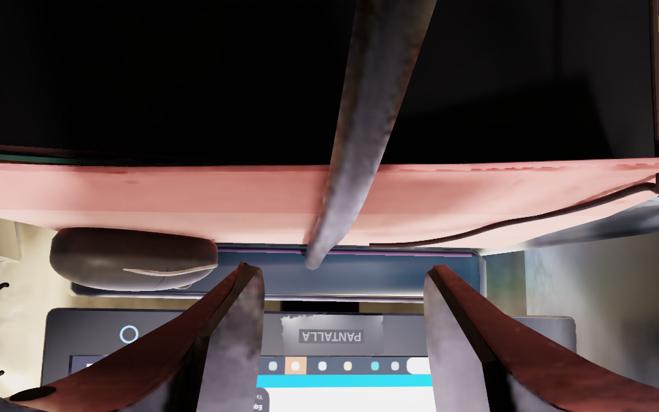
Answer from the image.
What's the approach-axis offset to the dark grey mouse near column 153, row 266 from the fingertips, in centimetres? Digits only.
10
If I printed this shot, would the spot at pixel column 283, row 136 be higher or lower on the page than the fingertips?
Higher
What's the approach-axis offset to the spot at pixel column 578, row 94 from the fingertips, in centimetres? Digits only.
10
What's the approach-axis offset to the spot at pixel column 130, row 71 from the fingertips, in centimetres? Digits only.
8
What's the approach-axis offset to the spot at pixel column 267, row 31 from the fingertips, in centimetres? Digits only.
10
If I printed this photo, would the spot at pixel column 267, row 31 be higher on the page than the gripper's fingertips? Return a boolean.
True
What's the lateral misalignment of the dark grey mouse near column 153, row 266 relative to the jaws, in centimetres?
left by 10
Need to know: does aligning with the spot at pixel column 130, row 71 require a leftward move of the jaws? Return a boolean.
True
